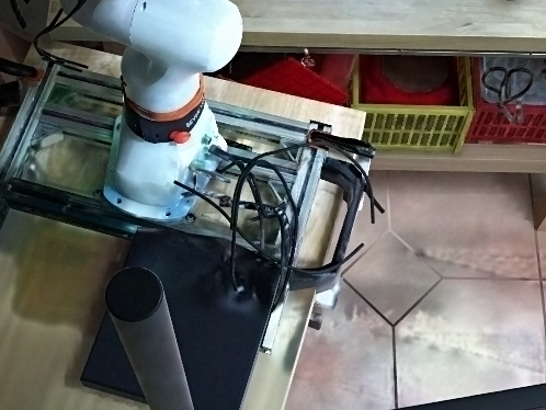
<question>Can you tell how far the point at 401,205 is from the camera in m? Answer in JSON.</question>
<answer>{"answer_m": 2.53}</answer>
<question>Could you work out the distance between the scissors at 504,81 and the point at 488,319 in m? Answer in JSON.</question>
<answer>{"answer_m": 0.77}</answer>
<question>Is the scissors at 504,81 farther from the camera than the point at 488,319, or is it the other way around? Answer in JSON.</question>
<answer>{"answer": "point at 488,319"}</answer>
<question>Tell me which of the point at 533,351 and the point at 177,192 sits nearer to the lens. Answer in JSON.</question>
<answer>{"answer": "point at 177,192"}</answer>
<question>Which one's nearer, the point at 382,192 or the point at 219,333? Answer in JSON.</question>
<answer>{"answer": "point at 219,333"}</answer>
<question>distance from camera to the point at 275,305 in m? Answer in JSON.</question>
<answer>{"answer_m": 1.51}</answer>
